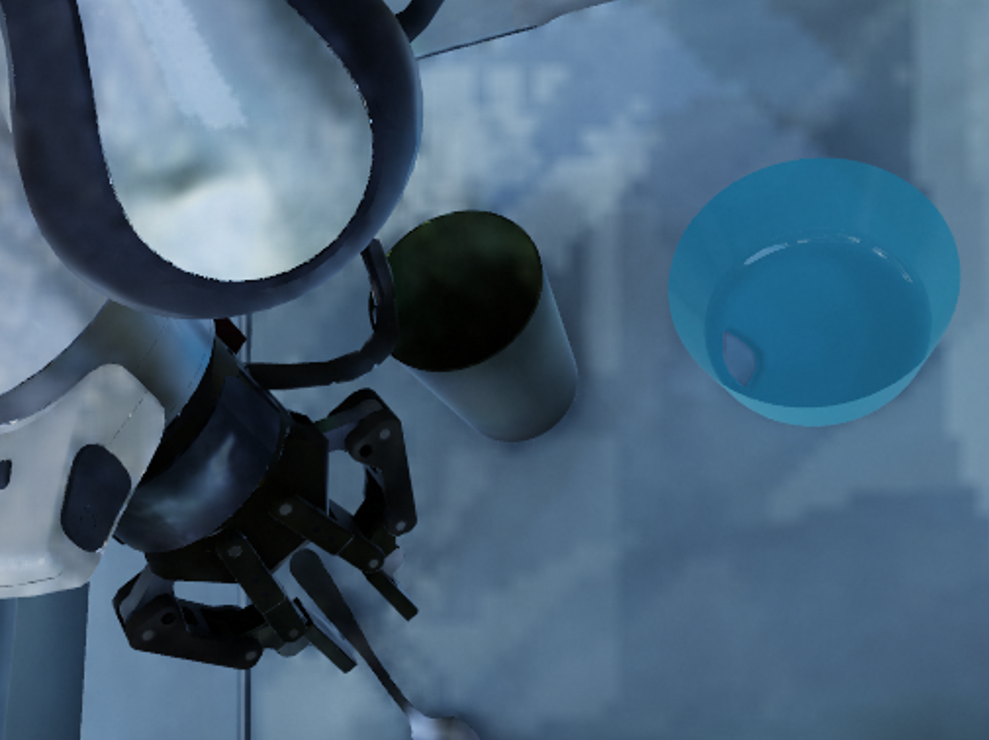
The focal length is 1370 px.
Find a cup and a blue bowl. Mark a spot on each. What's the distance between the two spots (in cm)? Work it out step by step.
Cup: at (502, 329), depth: about 65.4 cm
Blue bowl: at (784, 261), depth: about 63.3 cm
Offset across the image: about 13.4 cm
Depth offset = 65.4 - 63.3 = 2.1 cm
Total distance = sqrt(offset across the image^2 + depth offset^2) = sqrt(13.4^2 + 2.1^2) = 13.6 cm
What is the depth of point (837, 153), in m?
0.65
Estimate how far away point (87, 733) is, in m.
0.65
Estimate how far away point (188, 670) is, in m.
0.65
